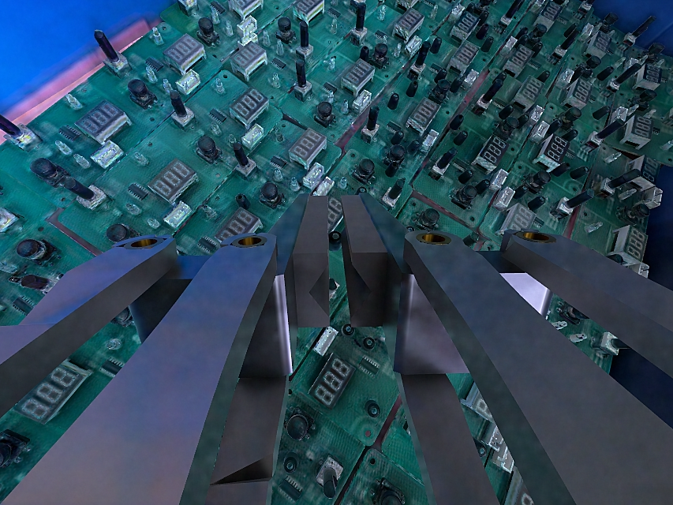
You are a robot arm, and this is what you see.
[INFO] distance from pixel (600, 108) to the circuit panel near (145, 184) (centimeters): 34.0
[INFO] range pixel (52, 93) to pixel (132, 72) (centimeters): 4.8
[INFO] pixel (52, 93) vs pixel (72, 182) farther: pixel (52, 93)
